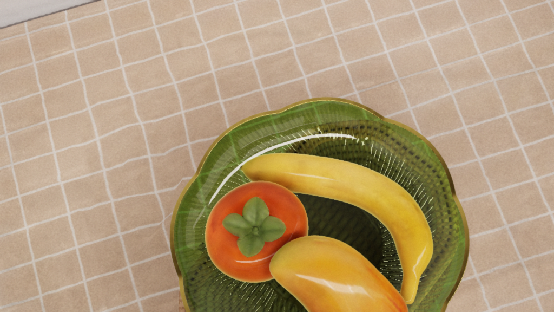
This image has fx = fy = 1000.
Input: How far back from the lens is the orange persimmon seen at (250, 239), in inches? Round it. Tell me briefly.
Output: 32 inches, roughly.
Input: What is the distance between the camera and the point at (493, 235), in inches? Round it. Tell me briefly.
Output: Its depth is about 40 inches.
Input: Give me the range from the camera to the point at (397, 304). Report lengths in inches. Round it. Tell me briefly.
Output: The camera is 31 inches from the point at (397, 304).
Input: What's the additional depth of the point at (224, 9) compared with the yellow banana seen at (290, 170), in inches? Round it. Tell me briefly.
Output: The gap is 11 inches.
Input: From the viewpoint of this shot, is the point at (7, 84) under 20 inches away?
Output: No
Input: Looking at this photo, is the point at (507, 5) farther from the camera than the point at (285, 240)?
Output: Yes
